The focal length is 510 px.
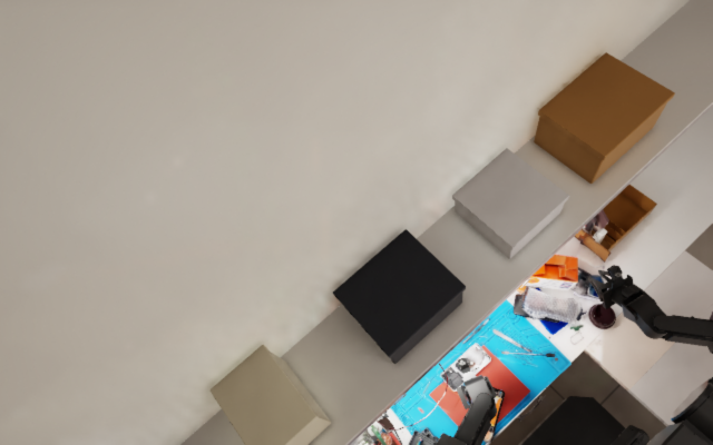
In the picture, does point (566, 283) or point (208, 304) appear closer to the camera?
point (208, 304)

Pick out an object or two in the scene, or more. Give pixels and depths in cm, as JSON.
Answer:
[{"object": "storage box", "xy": [618, 115], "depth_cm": 132.2}, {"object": "bubble wrapped screen", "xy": [562, 313], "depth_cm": 168.8}, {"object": "white phone housing", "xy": [484, 357], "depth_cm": 169.7}]

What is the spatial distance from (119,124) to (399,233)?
85.5 cm

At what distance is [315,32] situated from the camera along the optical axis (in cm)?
67.8

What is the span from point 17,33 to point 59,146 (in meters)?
0.130

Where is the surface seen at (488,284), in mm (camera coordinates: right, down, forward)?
(347, 163, 1348)

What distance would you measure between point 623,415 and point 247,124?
2247mm

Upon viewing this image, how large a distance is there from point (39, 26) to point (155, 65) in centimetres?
11.9

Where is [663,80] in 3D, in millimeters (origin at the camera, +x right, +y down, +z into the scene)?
(909, -421, 1519)

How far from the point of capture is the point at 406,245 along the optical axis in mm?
1292

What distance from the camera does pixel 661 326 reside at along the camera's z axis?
4.429 ft

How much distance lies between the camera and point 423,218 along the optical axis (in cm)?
137.7

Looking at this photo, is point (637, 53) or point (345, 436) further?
point (637, 53)

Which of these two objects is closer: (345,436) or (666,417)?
(345,436)

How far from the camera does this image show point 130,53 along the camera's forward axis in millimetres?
530

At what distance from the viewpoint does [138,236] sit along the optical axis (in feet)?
2.342

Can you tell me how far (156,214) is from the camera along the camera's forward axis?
708 mm

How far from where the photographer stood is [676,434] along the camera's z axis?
107.9 centimetres
